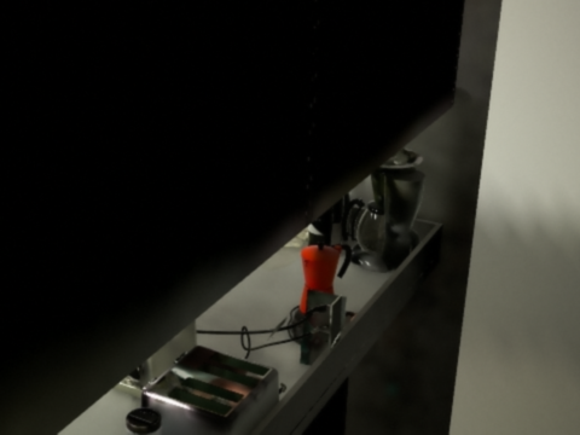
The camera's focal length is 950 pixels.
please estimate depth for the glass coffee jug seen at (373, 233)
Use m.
2.92 meters.
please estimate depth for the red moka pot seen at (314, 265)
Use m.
2.49 meters.
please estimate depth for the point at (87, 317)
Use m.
1.31 meters.
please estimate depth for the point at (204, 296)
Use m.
1.63 meters.
